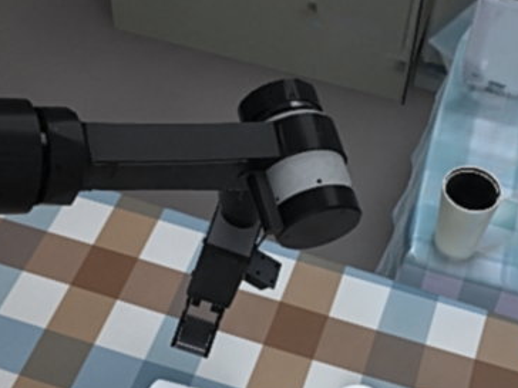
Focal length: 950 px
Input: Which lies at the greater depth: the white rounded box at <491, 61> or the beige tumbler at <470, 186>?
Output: Farther: the white rounded box
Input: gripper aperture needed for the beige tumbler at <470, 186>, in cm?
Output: About 7 cm.
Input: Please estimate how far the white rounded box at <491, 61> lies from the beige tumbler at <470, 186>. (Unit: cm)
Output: That's roughly 29 cm.
